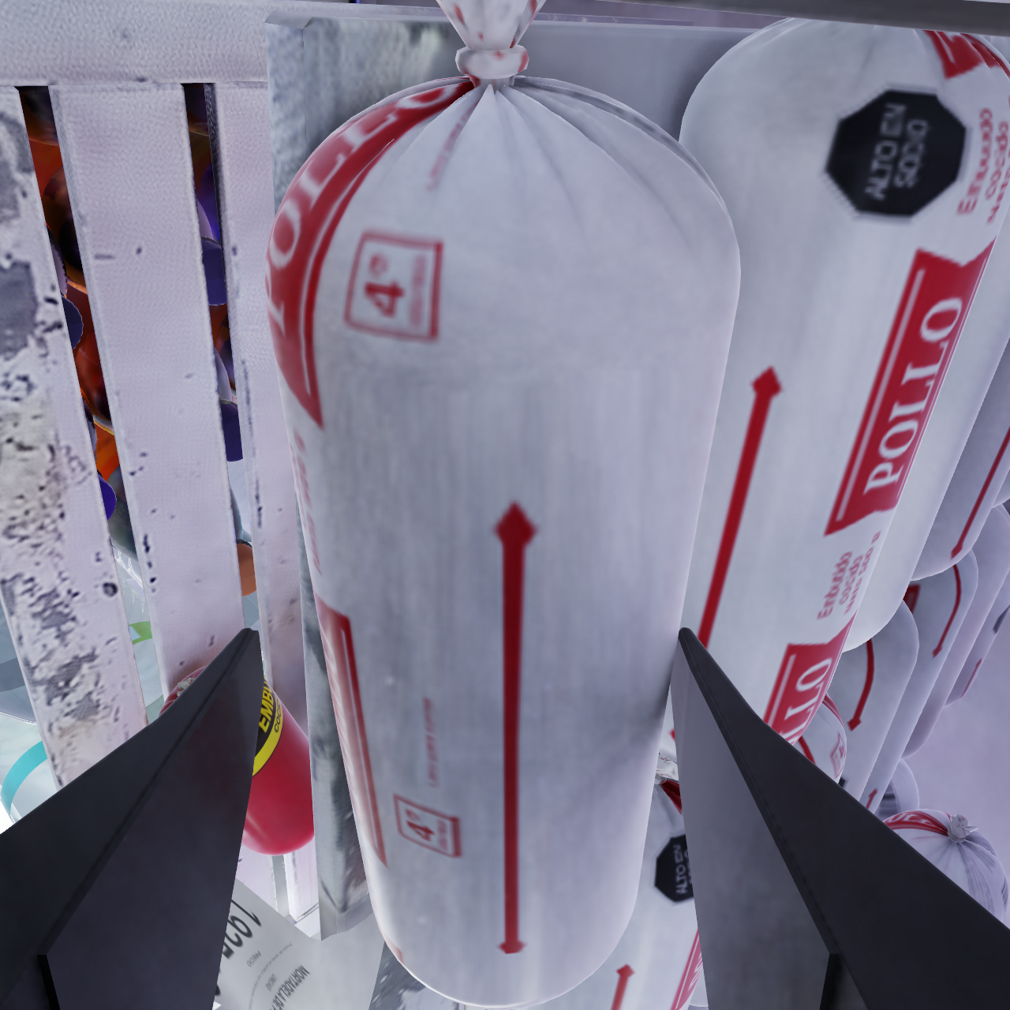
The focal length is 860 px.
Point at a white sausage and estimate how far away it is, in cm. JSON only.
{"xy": [465, 530], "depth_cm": 10.1}
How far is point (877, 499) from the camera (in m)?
0.18
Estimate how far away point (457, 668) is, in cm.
11.6
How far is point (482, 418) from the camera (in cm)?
9.2
